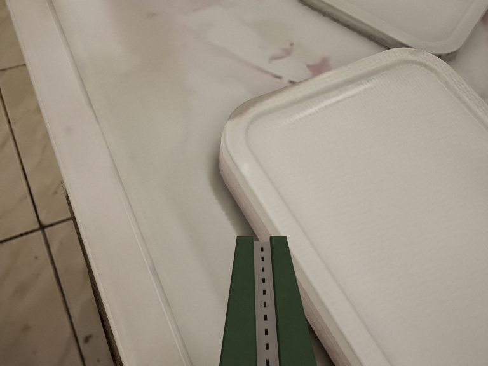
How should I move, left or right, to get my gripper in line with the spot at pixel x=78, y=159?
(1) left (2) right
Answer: (1) left
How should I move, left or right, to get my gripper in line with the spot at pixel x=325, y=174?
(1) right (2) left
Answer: (1) right
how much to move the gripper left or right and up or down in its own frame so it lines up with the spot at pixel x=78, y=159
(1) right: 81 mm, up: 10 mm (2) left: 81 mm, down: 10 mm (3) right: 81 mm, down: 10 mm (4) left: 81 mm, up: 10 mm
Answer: (2) left: 81 mm, down: 10 mm
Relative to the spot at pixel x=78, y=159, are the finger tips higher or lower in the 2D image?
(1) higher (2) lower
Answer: (2) lower
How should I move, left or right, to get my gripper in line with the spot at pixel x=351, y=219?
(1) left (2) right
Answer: (2) right
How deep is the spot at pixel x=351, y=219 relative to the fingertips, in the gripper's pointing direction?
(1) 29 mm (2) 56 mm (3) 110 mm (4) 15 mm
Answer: (2) 56 mm
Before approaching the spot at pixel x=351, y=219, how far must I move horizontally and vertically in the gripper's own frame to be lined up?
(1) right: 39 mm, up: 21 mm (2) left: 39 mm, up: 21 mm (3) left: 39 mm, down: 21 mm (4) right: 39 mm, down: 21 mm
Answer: (4) right: 39 mm, down: 21 mm
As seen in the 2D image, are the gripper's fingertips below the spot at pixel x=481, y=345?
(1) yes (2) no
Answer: (2) no
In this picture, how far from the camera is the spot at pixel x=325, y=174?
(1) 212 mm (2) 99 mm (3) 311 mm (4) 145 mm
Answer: (1) 212 mm
